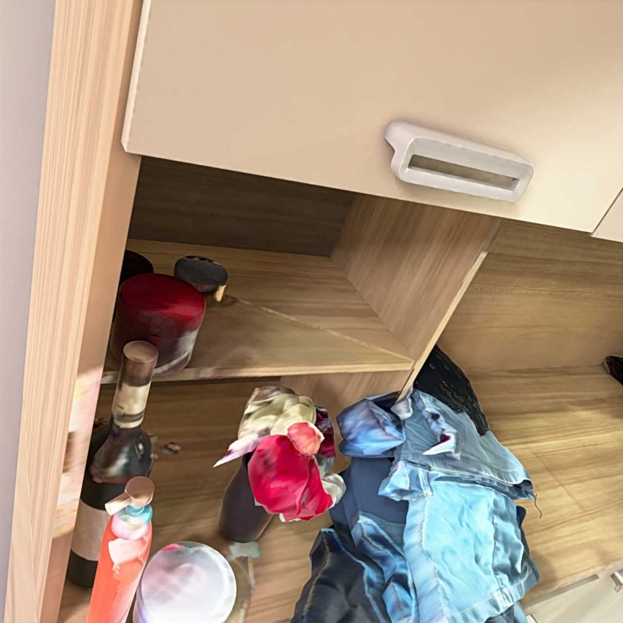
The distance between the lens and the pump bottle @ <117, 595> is 17 inches.
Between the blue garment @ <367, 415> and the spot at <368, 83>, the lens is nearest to the spot at <368, 83>.
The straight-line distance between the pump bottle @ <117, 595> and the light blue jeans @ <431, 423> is 15 inches.
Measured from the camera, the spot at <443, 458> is 26 inches away.
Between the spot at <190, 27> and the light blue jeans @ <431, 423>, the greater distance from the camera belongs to the light blue jeans @ <431, 423>.
